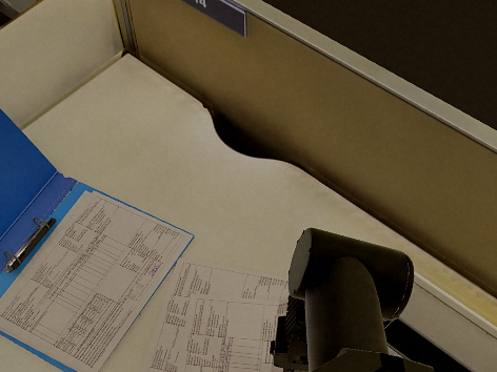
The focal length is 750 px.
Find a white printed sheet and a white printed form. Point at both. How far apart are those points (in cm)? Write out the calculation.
White printed sheet: pixel (67, 219), depth ≈ 132.9 cm
White printed form: pixel (85, 317), depth ≈ 121.2 cm
Offset in the image plane ≈ 16.7 cm
Depth offset = 132.9 − 121.2 = 11.7 cm
Total distance = √(offset in the image plane² + depth offset²) = √(16.7² + 11.7²) = 20.4 cm
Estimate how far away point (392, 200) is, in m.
1.249
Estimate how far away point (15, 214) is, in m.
1.333
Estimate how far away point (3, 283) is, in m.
1.266
